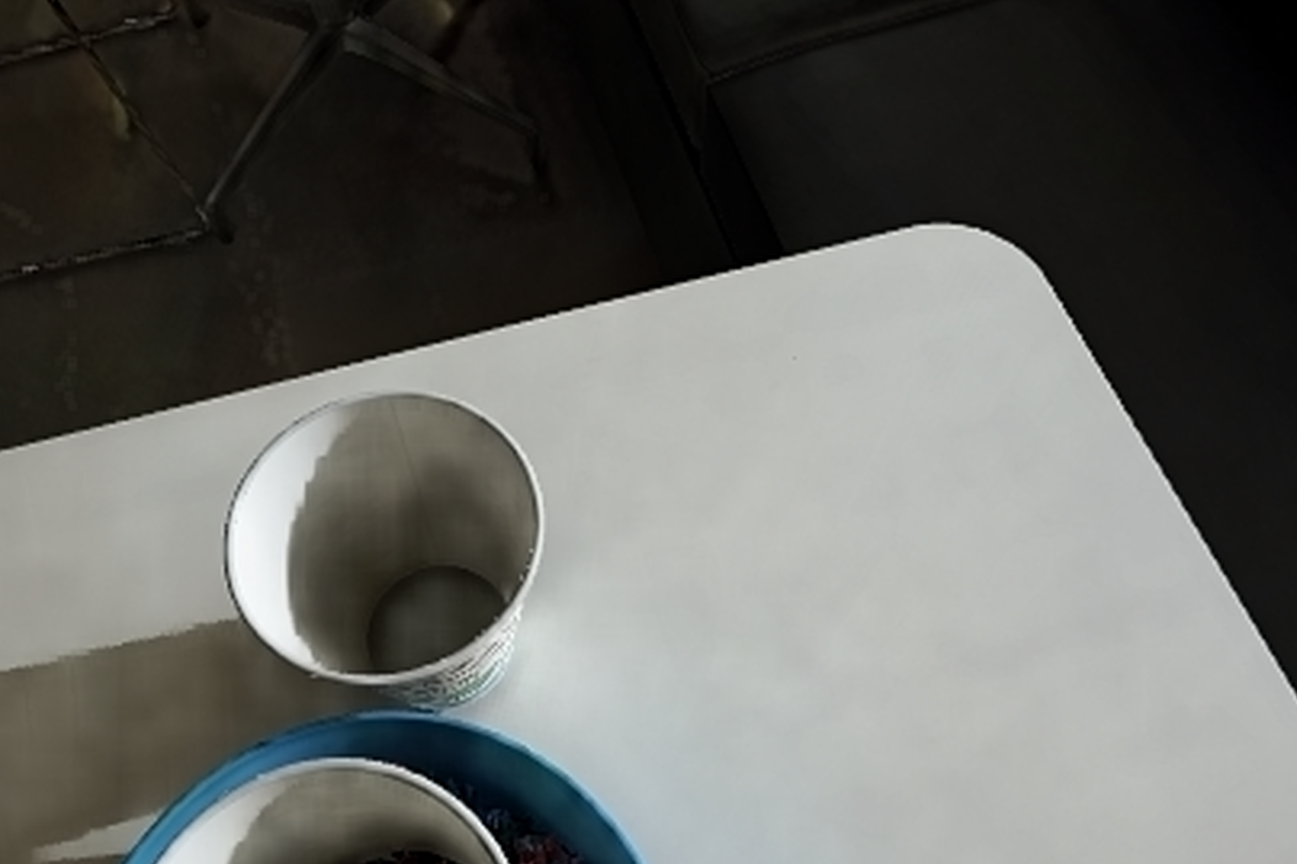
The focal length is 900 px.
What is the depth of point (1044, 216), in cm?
72.2
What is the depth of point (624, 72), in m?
1.11
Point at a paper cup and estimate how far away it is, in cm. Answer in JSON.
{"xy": [412, 493], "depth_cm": 31.2}
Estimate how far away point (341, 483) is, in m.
0.29
